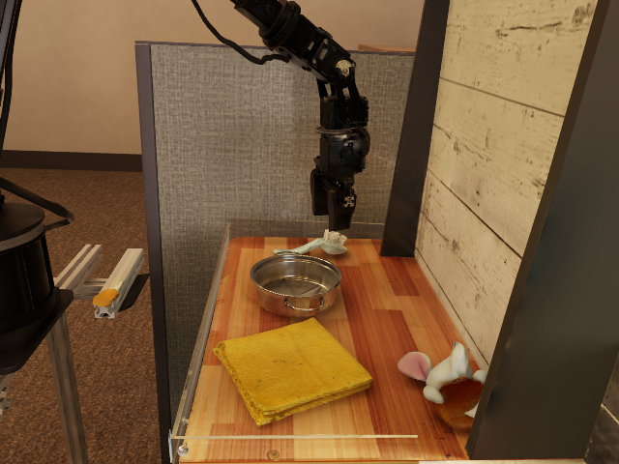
At what distance from the camera does the plush toy at x=464, y=387 appear? (in inches)
It's about 14.8 inches away.
The yellow towel at x=279, y=368 is how far from the camera? (in inches)
That's 16.2 inches.
Estimate the distance that separates the point at x=127, y=228 and the point at x=382, y=354. (in inches)
About 70.9 inches, straight-line.
I want to know how far the point at x=322, y=348 is from the camera. (in inches)
Around 17.3 inches.
What's the as-the-crow-flies distance from the silver metal pot at x=287, y=293 to the point at x=156, y=445? (in inches)
Straight line: 25.9 inches.
How far back is the light blue brush at x=332, y=245 relative to the silver metal pot at x=287, y=293, as seen by the camera? (in inches)
It's 3.5 inches farther away.
So how far away from us is the point at x=127, y=228 in this picture? (in inches)
Close to 81.0 inches.
Need depth of the point at x=262, y=427 from the camera. (in inches)
It's roughly 14.4 inches from the lens.
